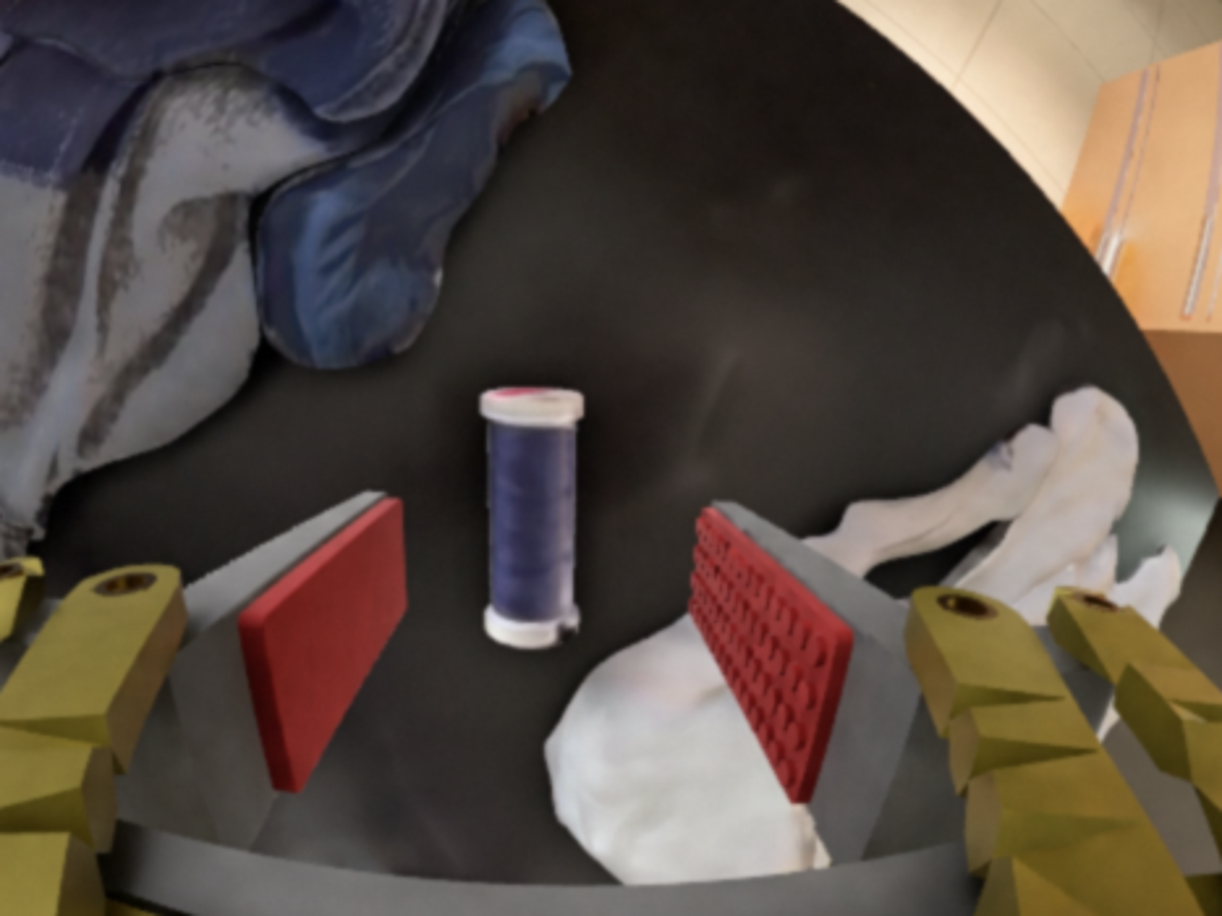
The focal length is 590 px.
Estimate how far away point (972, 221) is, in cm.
12.7
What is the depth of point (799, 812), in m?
0.153
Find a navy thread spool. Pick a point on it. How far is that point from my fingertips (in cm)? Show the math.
Where the fingertips would meet: at (547, 556), depth ~ 10.9 cm
Navy thread spool: at (527, 535), depth ~ 13.0 cm
Ahead = object depth - fingertip depth = 13.0 - 10.9 = 2.1 cm
Right of the fingertips ~ -0.5 cm
Down from the fingertips ~ -0.4 cm
Straight-line distance = sqrt(ahead**2 + right**2 + down**2) = sqrt(2.1**2 + (-0.5)**2 + (-0.4)**2) = 2.2 cm
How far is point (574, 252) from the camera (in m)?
0.132
